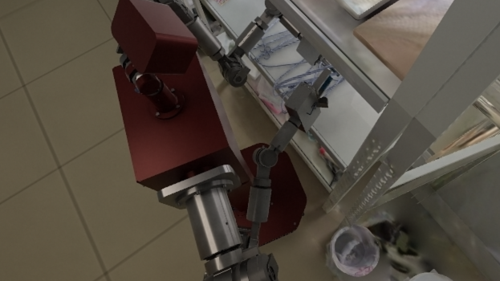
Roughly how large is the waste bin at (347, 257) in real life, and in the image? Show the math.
Actual size: about 23.7 cm
Edges: (337, 267), (371, 233)
Apparent size = sqrt((371 - 337)^2 + (267 - 233)^2) = 48 px
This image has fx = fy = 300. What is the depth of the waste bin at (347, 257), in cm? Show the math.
Distance = focal length * actual size / apparent size = 300 * 23.7 / 48 = 148.1 cm
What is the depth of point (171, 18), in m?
0.45
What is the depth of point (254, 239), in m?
0.81
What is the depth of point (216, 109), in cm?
57.6
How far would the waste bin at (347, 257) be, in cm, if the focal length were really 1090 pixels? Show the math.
Distance = focal length * actual size / apparent size = 1090 * 23.7 / 48 = 538.2 cm
